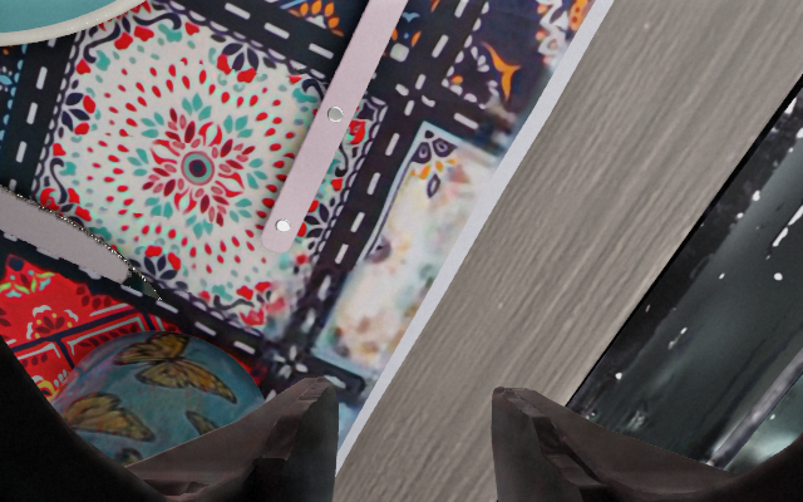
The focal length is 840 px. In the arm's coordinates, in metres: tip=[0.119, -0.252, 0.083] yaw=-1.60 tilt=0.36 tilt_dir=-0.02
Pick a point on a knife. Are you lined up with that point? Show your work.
Knife: pixel (29, 217)
Going straight down, the gripper lands at: (406, 129)
Error right in the image ≈ -0.139 m
Error up in the image ≈ -0.033 m
Image right, in the arm's axes = (cos(yaw), sin(yaw)) = (cos(-1.60), sin(-1.60)) = (-0.029, -1.000)
Image up, in the arm's axes = (-sin(yaw), cos(yaw)) = (1.000, -0.029)
Move = error right * image right + error up * image up = -0.139 * (-0.029, -1.000) + (-0.033) * (1.000, -0.029) = (-0.029, 0.140) m
Target = tip + move = (0.119, -0.252) + (-0.029, 0.140) = (0.090, -0.112) m
Distance to move = sqrt((-0.029)^2 + 0.140^2) = 0.143 m
Lined up (within 0.02 m)? 0.143 >= 0.02, so no
